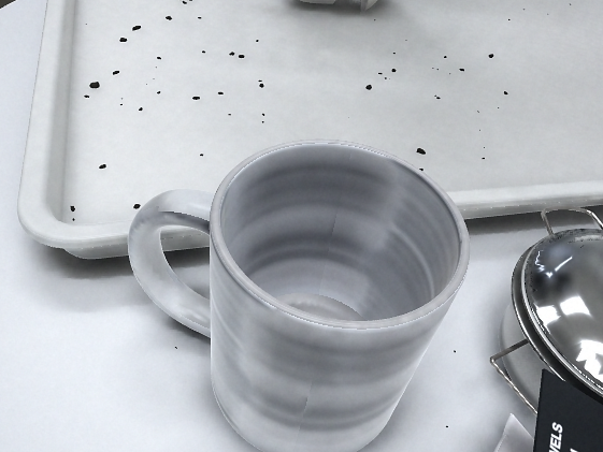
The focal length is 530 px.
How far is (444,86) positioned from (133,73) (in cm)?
22.9

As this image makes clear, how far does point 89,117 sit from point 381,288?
0.706 feet

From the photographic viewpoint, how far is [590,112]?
0.408 metres

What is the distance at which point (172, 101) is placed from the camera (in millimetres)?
353

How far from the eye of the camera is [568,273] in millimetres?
222

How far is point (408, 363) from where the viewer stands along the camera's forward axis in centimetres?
16.6

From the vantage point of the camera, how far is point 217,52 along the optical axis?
40.4 centimetres

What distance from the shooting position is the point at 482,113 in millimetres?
388

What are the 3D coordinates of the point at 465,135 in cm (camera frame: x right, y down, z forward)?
(11.3, -6.2, 36.6)

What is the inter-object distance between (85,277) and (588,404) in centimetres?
21.5

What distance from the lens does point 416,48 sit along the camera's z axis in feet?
1.465

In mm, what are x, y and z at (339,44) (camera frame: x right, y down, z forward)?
(31, -149, 436)

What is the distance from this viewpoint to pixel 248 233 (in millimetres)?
206

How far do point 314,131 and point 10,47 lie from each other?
229 mm

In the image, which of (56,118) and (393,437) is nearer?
(393,437)

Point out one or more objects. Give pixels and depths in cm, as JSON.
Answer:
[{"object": "shiny metal container", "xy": [522, 282], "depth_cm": 22.6}, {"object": "grey mug", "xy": [386, 238], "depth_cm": 21.3}]

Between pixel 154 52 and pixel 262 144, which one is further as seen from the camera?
pixel 154 52

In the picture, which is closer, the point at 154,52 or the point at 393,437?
the point at 393,437
